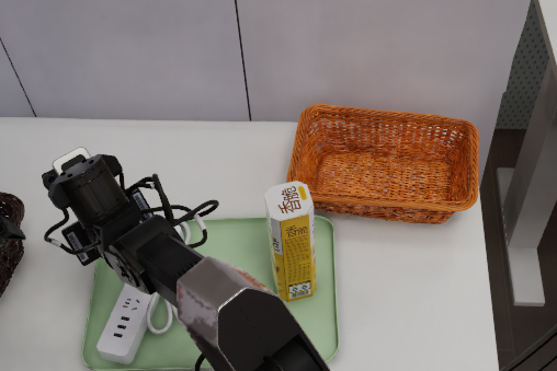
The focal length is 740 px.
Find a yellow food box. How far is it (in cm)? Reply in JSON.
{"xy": [292, 267], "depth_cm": 104.9}
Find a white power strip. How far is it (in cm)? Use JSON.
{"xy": [124, 341], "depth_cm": 106.2}
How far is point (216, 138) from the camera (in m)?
1.333
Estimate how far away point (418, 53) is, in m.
1.204
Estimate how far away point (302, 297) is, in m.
1.122
